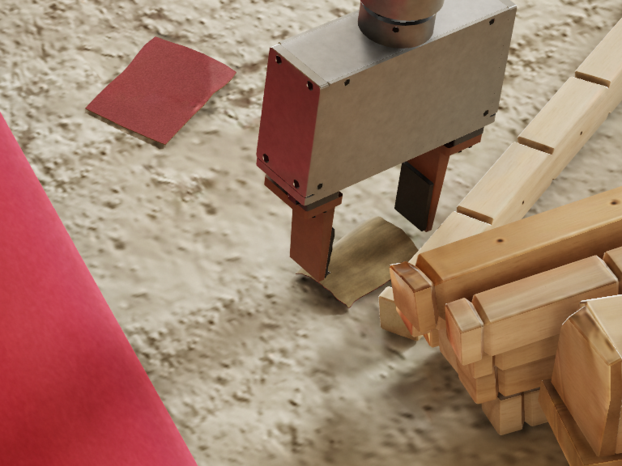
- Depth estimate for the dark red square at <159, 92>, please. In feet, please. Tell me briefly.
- Somewhere near 6.4 feet.
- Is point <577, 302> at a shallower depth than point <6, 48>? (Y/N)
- Y
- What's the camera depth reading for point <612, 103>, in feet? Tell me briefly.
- Approximately 6.3 feet.
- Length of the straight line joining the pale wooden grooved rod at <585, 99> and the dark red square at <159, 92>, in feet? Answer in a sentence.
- I'd say 0.9 feet.
